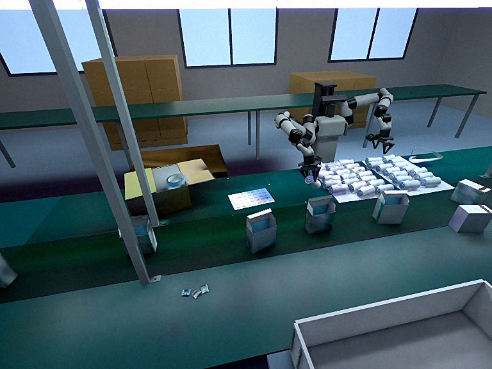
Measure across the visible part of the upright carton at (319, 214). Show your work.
True size ≈ 12.5 cm
Endpoints: (306, 212), (334, 217)
Size in pixels = √((334 - 306)² + (217 - 212)²) = 28 px
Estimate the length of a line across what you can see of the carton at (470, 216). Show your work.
True size ≈ 13.1 cm
Endpoints: (470, 205), (470, 233)
Size in pixels = 233 - 205 = 28 px
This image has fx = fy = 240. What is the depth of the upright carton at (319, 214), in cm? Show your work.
Depth = focal length · true size / size in pixels = 240 · 12.5 / 28 = 107.1 cm
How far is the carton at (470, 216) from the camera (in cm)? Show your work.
Depth = focal length · true size / size in pixels = 240 · 13.1 / 28 = 112.3 cm
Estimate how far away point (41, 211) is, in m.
1.274
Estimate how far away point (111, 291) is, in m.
0.866
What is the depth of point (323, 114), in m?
1.740
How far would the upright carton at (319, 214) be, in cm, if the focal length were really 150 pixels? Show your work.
Depth = focal length · true size / size in pixels = 150 · 12.5 / 28 = 67.0 cm
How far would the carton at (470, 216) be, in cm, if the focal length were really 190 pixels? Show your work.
Depth = focal length · true size / size in pixels = 190 · 13.1 / 28 = 88.9 cm
